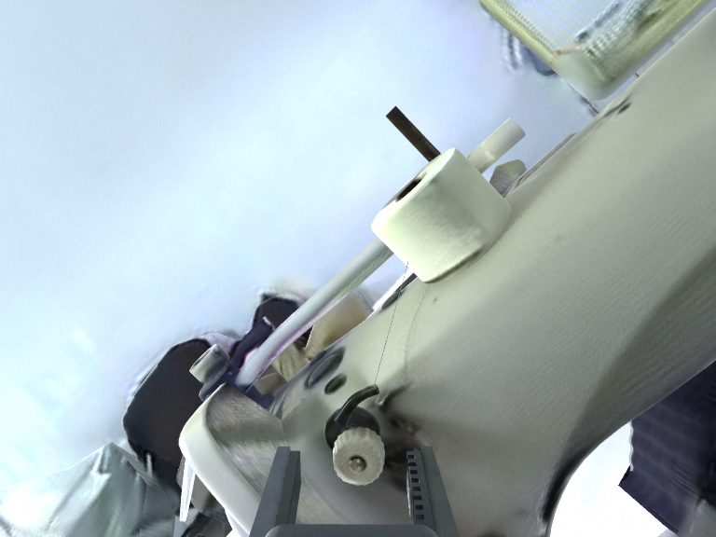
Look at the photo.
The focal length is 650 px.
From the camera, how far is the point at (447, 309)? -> 21.3 cm
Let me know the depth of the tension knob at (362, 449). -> 18.9 cm
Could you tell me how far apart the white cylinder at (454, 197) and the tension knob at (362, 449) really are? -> 8.6 cm
